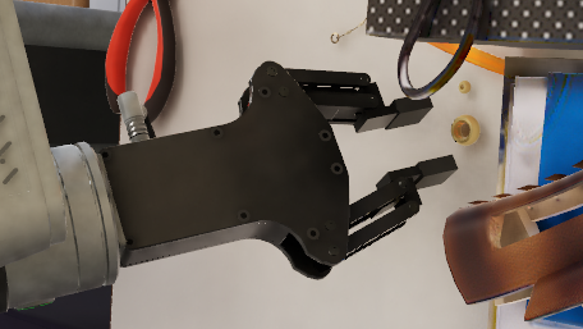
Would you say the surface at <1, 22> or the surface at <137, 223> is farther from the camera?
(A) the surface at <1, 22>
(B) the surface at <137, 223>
B
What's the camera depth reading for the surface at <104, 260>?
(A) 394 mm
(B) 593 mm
A
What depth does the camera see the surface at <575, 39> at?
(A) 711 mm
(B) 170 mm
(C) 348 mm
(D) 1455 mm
C
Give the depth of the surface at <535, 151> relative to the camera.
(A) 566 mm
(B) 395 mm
B
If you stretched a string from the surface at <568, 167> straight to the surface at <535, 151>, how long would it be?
16 mm.
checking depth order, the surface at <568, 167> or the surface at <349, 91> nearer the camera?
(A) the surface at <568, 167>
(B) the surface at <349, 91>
A
